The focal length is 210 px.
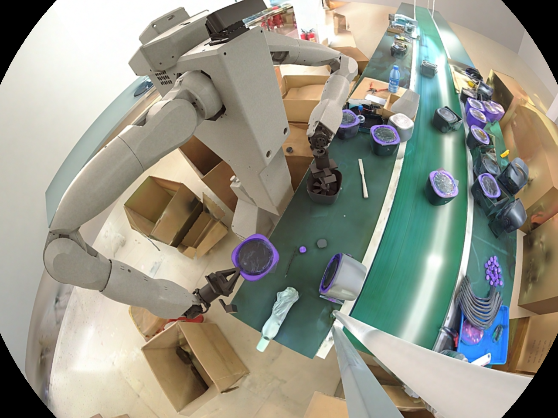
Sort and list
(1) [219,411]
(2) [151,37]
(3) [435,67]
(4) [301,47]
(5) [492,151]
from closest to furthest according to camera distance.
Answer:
(2) [151,37] → (4) [301,47] → (5) [492,151] → (1) [219,411] → (3) [435,67]

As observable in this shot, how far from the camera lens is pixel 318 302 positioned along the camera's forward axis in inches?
28.91

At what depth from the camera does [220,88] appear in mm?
451

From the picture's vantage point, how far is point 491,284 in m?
0.545

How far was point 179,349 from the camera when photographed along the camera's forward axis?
1333 mm

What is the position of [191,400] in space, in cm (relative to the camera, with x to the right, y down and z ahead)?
(-61.1, 133.8, 94.4)

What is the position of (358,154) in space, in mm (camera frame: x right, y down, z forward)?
(410, -282, 1007)

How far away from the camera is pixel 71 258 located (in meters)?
0.272

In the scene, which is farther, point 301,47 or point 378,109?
point 378,109

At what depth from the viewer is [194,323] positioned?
120.3 cm

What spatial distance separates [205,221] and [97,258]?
151.7 cm

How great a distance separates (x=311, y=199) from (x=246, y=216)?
0.568 meters

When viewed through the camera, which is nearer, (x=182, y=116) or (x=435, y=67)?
(x=182, y=116)

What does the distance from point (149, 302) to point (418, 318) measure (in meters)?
0.918

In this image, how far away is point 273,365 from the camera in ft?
4.063

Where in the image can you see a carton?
(149, 203)

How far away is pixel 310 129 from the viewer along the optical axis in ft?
2.274

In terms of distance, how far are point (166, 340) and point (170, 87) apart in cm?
151.6
